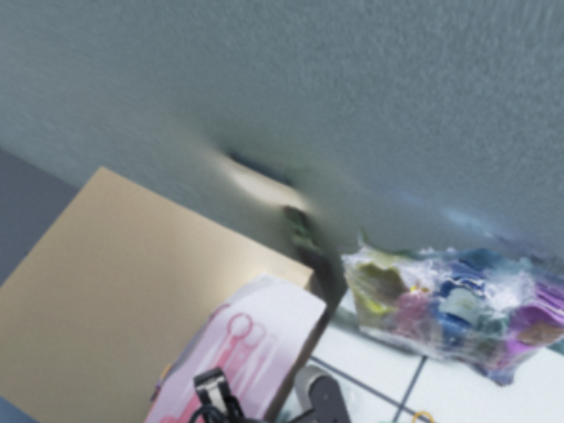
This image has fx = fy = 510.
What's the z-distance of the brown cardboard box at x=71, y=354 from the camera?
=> 674 millimeters
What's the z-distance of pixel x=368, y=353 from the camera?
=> 738 millimeters
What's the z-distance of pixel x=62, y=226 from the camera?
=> 764 millimeters
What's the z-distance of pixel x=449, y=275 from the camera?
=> 530 millimeters
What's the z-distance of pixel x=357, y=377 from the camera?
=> 725 millimeters
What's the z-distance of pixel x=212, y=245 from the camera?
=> 702 millimeters
